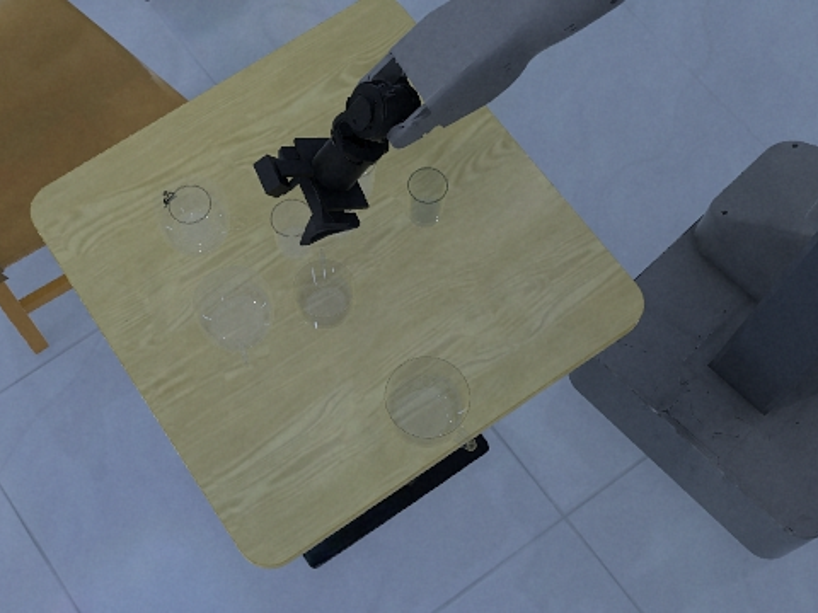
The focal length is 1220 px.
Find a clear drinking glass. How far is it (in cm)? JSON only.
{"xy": [426, 210], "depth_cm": 154.1}
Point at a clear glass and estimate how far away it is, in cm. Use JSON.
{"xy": [193, 222], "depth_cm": 152.4}
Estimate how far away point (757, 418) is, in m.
2.013
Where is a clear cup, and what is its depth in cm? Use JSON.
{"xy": [241, 324], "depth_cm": 155.6}
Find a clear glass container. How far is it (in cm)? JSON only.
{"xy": [314, 286], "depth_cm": 156.5}
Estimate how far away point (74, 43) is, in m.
2.128
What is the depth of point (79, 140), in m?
2.056
